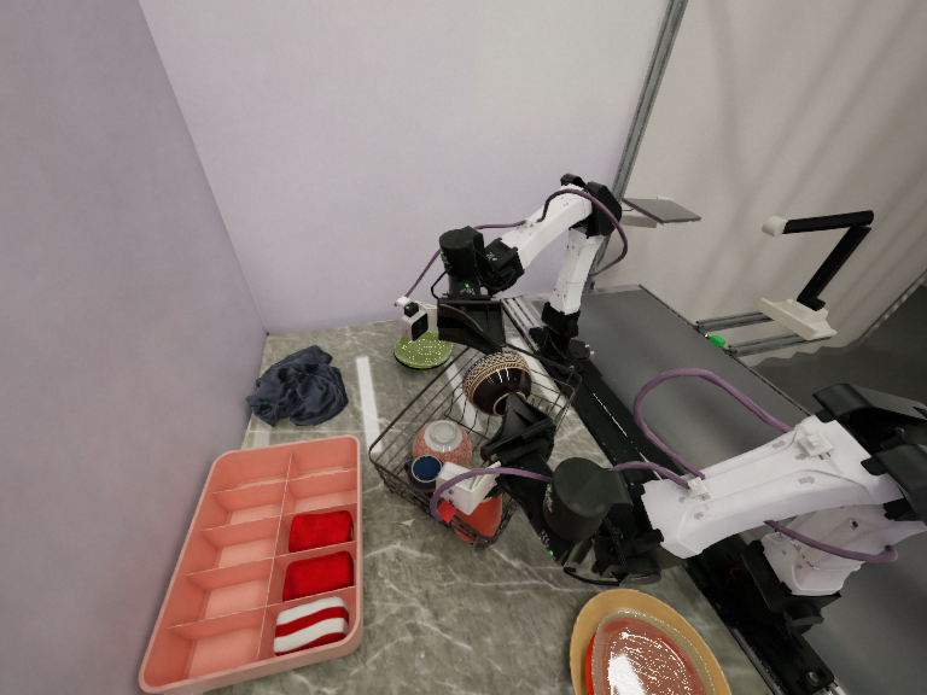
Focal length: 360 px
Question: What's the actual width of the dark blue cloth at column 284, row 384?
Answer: around 209 millimetres

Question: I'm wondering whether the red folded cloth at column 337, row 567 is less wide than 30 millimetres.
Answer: no

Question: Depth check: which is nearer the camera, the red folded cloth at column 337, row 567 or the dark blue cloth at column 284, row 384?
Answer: the red folded cloth

